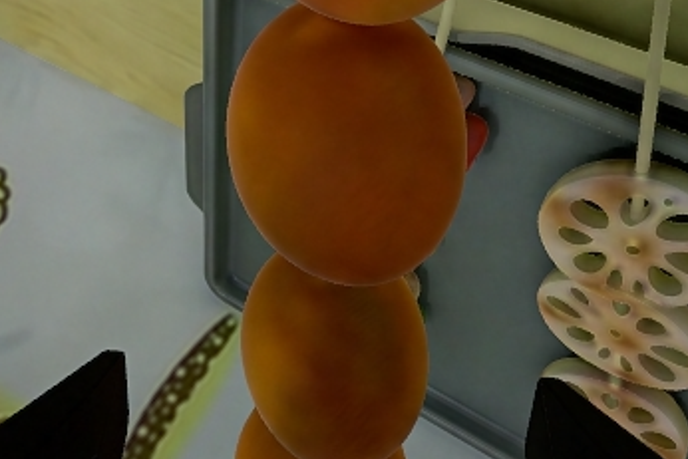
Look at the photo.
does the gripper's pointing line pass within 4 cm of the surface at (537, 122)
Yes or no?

no

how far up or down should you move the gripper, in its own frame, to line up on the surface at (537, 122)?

down 1.6 cm

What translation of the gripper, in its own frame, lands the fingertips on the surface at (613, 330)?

right 9.8 cm, down 8.6 cm, forward 13.2 cm

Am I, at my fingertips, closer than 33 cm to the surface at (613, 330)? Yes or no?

yes

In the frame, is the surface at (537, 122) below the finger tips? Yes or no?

no

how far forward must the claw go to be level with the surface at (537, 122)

14.6 cm

